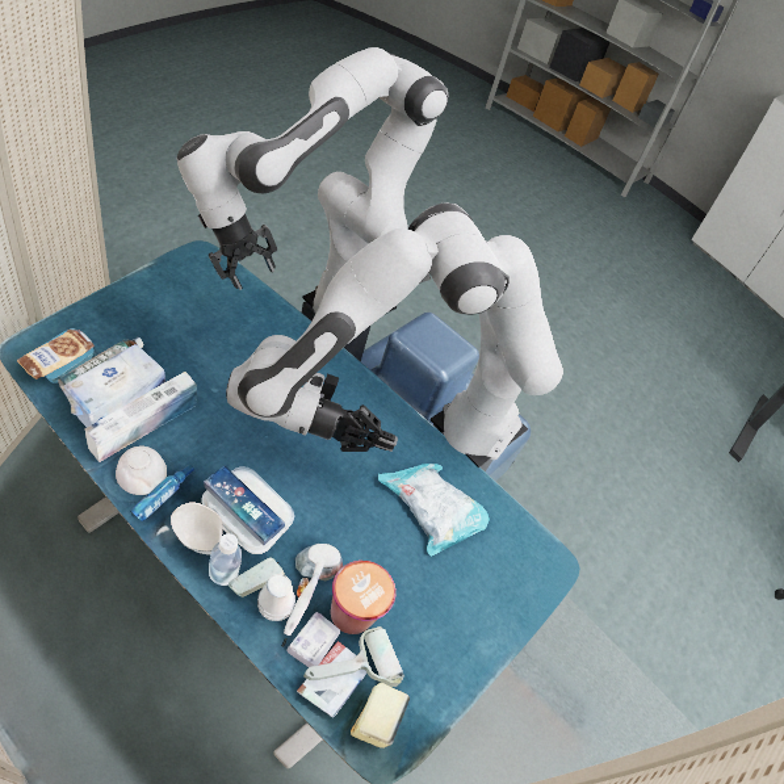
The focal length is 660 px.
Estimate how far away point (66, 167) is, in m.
1.804
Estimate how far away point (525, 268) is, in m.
1.045
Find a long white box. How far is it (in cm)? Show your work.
Position in the image: (122, 435)
Edges: (88, 447), (196, 384)
Apparent size = sqrt((196 - 88)^2 + (447 - 384)^2) = 125 px
Real size ≈ 28.0 cm
Distance from the camera = focal length * real size / apparent size = 660 * 28.0 / 125 = 147.8 cm
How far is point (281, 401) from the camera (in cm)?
114.6
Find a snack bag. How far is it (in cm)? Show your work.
Position in the image: (445, 506)
Edges: (413, 467), (462, 539)
Apparent size = sqrt((462 - 413)^2 + (539 - 467)^2) = 87 px
Real size ≈ 20.1 cm
Distance from the camera = focal length * real size / apparent size = 660 * 20.1 / 87 = 152.5 cm
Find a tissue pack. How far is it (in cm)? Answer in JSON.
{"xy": [84, 398], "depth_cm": 138.7}
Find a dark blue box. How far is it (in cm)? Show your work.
Position in the image: (240, 510)
Edges: (214, 474), (275, 535)
Apparent size = sqrt((275 - 214)^2 + (535 - 474)^2) = 86 px
Real size ≈ 17.9 cm
Distance from the camera = focal length * real size / apparent size = 660 * 17.9 / 86 = 137.4 cm
